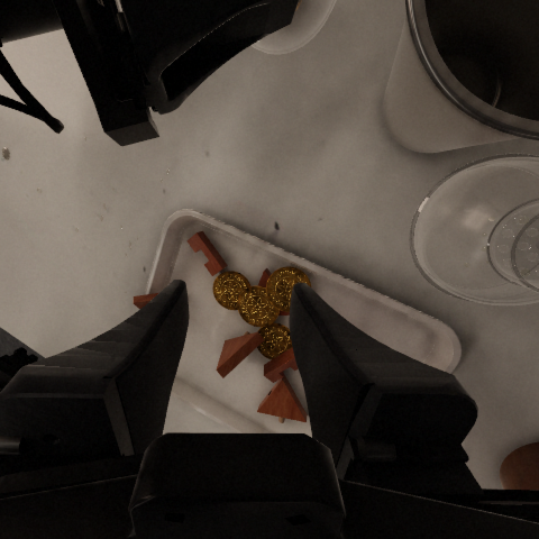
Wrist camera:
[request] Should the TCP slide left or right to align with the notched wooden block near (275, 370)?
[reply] Right.
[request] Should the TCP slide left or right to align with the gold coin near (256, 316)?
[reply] Right.
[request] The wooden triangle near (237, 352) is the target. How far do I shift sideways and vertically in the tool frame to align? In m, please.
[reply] 0.003 m left and 0.089 m down.
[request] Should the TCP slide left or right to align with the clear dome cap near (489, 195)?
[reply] Right.
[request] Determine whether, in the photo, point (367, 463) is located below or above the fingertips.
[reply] Below.
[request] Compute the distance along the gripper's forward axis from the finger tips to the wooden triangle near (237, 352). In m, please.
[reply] 0.058 m.
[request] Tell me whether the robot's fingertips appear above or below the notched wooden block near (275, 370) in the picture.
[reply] Above.
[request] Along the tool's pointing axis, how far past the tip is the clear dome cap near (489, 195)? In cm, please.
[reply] 3.4 cm.
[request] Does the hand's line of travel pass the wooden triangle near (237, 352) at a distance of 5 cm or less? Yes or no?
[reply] No.
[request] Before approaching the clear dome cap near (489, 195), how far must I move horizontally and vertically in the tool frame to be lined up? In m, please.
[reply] 0.120 m right and 0.038 m up.
